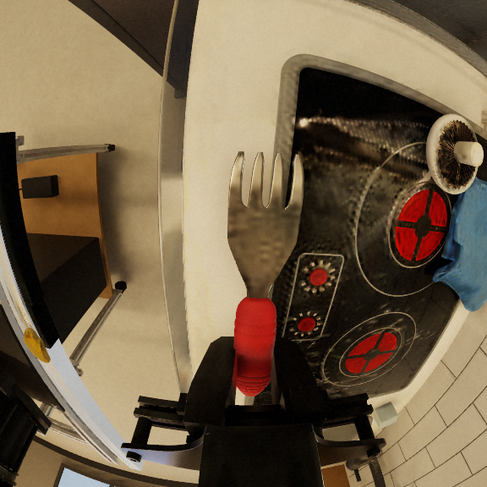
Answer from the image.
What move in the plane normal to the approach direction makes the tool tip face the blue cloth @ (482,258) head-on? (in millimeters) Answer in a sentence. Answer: Before approaching the blue cloth, the arm must first move 194 mm to the right and 36 mm up.
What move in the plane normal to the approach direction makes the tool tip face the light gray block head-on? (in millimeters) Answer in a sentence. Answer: Before approaching the light gray block, the arm must first move 170 mm to the right and 170 mm down.
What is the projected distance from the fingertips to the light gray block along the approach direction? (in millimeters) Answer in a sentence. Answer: Along where the gripper points, the separation between its tips and the light gray block is 24 mm.
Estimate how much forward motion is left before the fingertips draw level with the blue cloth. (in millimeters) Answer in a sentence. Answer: The forward offset of the blue cloth from the gripper's fingertips along the gripper's axis is 28 mm.
